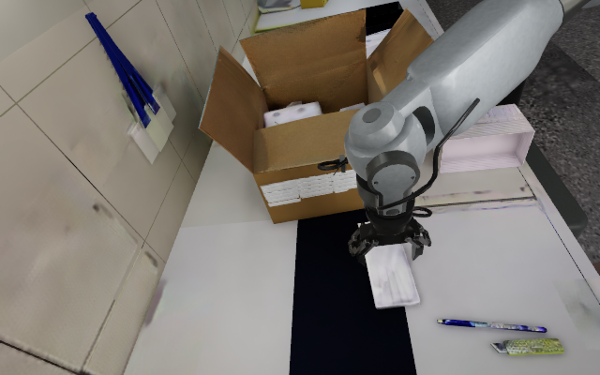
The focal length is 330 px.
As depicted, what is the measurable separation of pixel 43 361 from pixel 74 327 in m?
0.057

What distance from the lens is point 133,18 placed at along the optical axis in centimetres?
71.9

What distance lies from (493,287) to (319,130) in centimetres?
43.7

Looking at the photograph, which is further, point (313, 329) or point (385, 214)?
point (313, 329)

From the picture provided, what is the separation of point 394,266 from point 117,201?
0.537 m

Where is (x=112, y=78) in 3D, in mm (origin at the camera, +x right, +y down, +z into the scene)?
(-366, -213, 635)

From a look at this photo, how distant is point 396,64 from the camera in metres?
0.760

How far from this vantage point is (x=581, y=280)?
0.540 meters

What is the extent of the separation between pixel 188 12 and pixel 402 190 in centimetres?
92.4

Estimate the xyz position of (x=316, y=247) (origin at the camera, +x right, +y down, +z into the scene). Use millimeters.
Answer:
(35, 128, 690)

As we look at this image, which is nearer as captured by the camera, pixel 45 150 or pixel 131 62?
pixel 45 150

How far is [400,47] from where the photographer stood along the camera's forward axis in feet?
2.522

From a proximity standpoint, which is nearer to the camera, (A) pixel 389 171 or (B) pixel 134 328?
(A) pixel 389 171

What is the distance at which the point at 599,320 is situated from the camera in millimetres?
497

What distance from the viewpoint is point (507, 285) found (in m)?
0.559

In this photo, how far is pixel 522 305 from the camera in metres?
0.533

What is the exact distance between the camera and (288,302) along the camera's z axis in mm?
619
